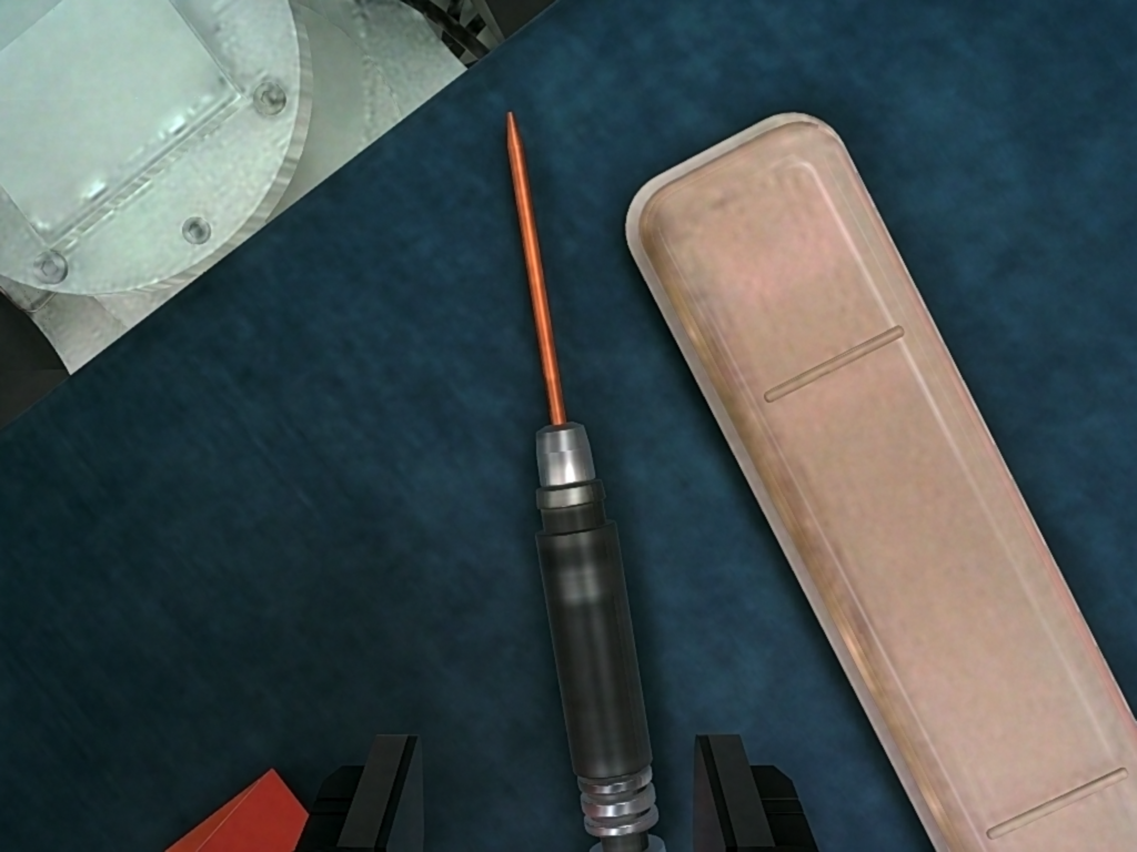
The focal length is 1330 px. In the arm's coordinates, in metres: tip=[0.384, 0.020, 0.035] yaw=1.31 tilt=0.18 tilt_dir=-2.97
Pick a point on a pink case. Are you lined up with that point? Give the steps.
Pink case: pixel (938, 517)
Spot straight below the gripper: (583, 694)
Error right in the picture ≈ 0.070 m
Error up in the picture ≈ 0.038 m
Picture right, in the arm's axes = (cos(yaw), sin(yaw)) = (cos(1.31), sin(1.31)) = (0.258, 0.966)
Picture up, in the arm's axes = (-sin(yaw), cos(yaw)) = (-0.966, 0.258)
Move = error right × picture right + error up × picture up = 0.070 × (0.258, 0.966) + 0.038 × (-0.966, 0.258) = (-0.019, 0.077) m
Target = tip + move = (0.384, 0.020) + (-0.019, 0.077) = (0.365, 0.097) m
Distance to move = √((-0.019)² + 0.077²) = 0.079 m
Lined up (within 0.02 m)? 0.079 ≥ 0.02, so no
